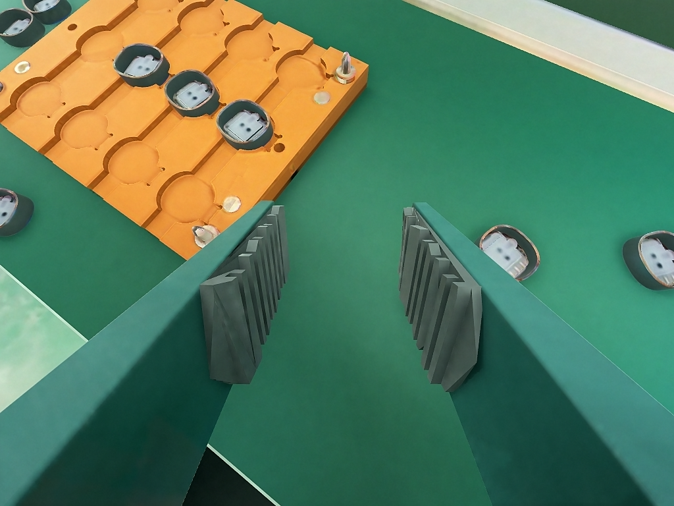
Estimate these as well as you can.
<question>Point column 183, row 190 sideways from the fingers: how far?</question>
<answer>left by 8.5 centimetres</answer>
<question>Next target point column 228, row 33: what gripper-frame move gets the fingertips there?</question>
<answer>left by 7.4 centimetres; up by 8.1 centimetres; forward by 13.0 centimetres</answer>
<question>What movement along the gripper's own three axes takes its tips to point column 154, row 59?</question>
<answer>left by 11.8 centimetres; up by 6.6 centimetres; forward by 11.7 centimetres</answer>
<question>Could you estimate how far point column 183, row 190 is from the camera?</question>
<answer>13.4 centimetres</answer>
